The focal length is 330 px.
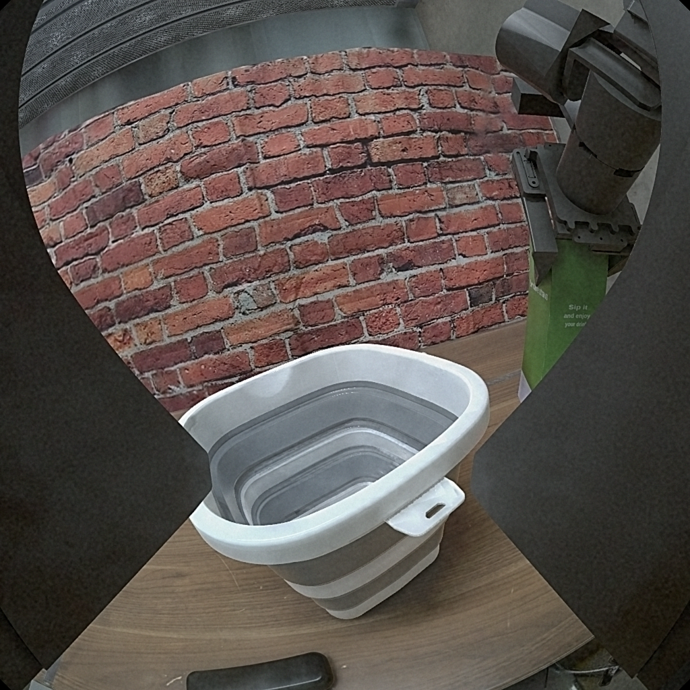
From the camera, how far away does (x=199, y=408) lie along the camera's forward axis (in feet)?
0.983

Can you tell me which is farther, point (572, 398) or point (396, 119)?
point (396, 119)

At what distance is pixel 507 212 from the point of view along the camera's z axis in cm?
78.7

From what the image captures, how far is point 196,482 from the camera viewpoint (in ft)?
0.243

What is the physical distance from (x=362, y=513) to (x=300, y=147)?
76.3cm

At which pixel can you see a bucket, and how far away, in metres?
[381, 464], 0.375 metres

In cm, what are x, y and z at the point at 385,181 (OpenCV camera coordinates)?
(9.6, -39.2, 72.4)

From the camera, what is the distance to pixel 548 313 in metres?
0.256

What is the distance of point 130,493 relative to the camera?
0.157 ft

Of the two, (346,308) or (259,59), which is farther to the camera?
(259,59)

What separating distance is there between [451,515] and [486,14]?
60.48 inches

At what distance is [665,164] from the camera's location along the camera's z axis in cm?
2.2

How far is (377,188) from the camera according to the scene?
28.55 inches

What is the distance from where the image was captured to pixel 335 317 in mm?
808

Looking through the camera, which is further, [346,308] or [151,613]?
[346,308]

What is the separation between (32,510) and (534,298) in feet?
1.191

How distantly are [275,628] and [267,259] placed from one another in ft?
2.284

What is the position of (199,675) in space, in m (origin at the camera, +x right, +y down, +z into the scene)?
(-0.132, 0.299, 0.170)
